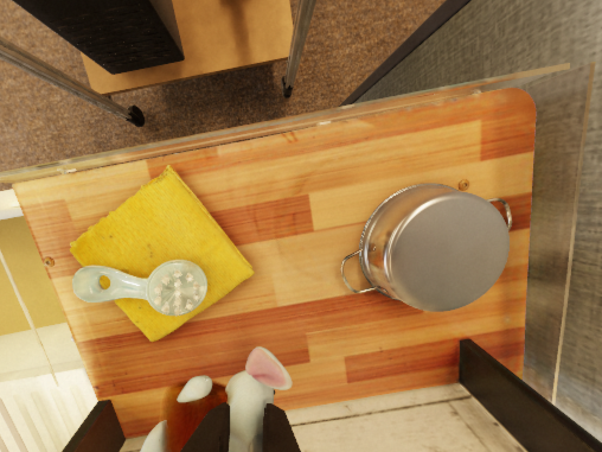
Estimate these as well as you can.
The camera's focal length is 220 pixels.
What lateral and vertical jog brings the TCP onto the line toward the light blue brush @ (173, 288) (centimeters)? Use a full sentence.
The horizontal and vertical correction to target the light blue brush @ (173, 288) is 5.5 centimeters left and 6.7 centimeters up.
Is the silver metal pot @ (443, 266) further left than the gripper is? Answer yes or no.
no
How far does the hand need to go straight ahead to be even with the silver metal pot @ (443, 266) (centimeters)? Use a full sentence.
In the pointing direction, the distance still to close between the jaws and the silver metal pot @ (443, 266) is 2.5 centimeters.
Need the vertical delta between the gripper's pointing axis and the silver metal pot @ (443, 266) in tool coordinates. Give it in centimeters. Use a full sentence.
To line the gripper up with the silver metal pot @ (443, 266) in its own frame, it must move 8.3 centimeters up.
